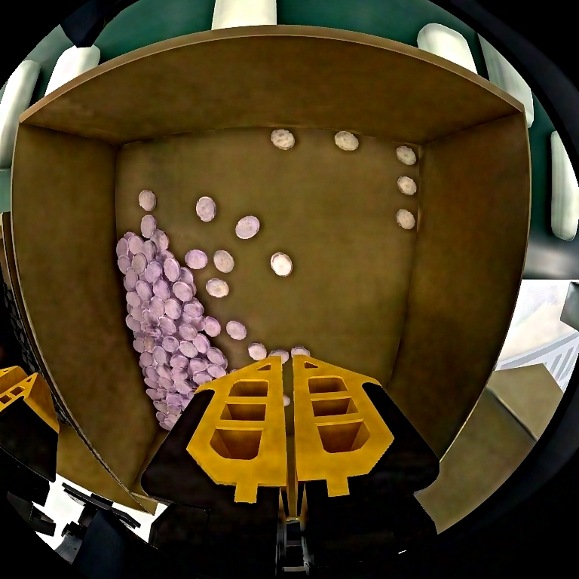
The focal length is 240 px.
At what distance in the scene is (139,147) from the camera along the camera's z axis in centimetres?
9.8

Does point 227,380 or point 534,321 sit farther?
point 534,321

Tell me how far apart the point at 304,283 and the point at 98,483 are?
0.815 ft

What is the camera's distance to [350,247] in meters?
0.120

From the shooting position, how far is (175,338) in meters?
0.123

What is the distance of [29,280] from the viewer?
0.054 meters

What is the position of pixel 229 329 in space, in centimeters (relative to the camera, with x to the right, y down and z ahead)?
(-3.3, 2.2, 13.0)

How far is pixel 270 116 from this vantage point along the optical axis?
87mm

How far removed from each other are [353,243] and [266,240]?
44mm

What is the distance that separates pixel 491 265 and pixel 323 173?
8.5 cm

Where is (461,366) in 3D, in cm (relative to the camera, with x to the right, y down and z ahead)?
(7.2, 3.2, 8.0)

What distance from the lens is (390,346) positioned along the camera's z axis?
0.460 ft

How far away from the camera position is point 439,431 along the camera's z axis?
86 mm

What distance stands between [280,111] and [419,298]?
4.47 inches

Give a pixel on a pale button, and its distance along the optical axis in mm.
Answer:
(245, 230), 113 mm

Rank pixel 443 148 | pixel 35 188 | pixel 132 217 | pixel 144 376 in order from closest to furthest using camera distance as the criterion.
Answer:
pixel 35 188
pixel 443 148
pixel 132 217
pixel 144 376

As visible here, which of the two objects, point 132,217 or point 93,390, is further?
point 132,217

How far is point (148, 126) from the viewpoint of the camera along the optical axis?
8.1cm

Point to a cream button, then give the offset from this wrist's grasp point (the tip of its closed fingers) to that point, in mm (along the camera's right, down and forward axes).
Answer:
(351, 142), offset (31, -102, 6)
